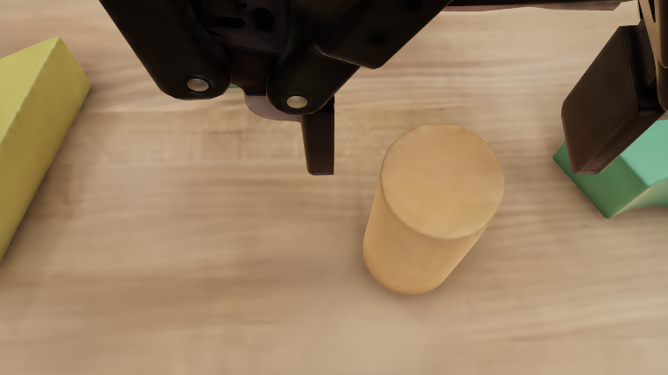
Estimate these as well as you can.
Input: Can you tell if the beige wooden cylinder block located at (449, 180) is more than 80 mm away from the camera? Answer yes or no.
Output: yes
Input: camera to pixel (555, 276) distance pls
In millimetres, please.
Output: 250 mm
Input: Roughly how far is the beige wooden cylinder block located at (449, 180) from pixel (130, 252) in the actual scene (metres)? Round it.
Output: 0.14 m
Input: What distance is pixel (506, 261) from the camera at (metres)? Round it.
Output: 0.25 m
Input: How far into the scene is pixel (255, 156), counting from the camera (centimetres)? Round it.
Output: 27 cm
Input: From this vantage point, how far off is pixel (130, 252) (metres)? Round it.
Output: 0.25 m
